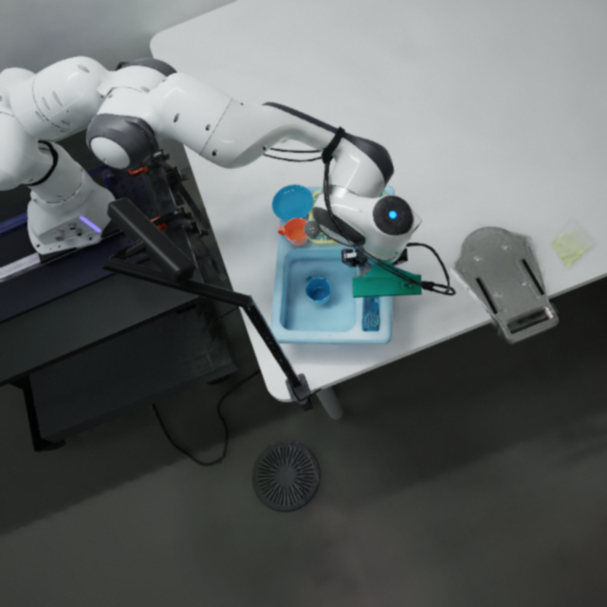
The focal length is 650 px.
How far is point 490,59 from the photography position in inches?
68.12

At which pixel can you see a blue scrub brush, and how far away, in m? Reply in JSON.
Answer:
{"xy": [369, 318], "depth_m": 1.417}

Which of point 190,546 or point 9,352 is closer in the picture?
point 9,352

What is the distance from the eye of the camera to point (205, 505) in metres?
2.078

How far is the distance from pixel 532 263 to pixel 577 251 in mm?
111

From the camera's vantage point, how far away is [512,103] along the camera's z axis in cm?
167.0

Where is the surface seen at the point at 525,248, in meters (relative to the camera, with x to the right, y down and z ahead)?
(0.513, -0.128, 1.501)

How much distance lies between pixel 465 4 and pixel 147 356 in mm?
1406

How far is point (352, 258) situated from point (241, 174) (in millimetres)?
543

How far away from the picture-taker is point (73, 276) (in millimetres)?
1549

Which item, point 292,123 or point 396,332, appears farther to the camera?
point 396,332

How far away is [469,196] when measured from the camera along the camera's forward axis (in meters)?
1.595

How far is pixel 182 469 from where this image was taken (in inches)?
83.94

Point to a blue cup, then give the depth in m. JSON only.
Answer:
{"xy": [317, 291], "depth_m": 1.523}

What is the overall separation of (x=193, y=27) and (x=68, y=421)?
126.6cm

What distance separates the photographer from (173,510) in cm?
208.9

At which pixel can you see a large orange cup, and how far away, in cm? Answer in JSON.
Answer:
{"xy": [290, 230], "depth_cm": 151.1}

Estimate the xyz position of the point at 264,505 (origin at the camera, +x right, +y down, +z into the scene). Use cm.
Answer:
(-12.4, 63.5, 204.9)

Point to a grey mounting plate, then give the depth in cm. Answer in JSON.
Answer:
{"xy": [513, 269], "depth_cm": 148.7}

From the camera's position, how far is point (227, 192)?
67.46 inches

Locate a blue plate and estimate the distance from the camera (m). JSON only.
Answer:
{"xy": [292, 200], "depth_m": 1.548}

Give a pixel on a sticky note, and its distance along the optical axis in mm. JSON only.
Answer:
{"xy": [564, 243], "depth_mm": 1509}

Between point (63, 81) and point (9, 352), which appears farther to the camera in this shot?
point (9, 352)
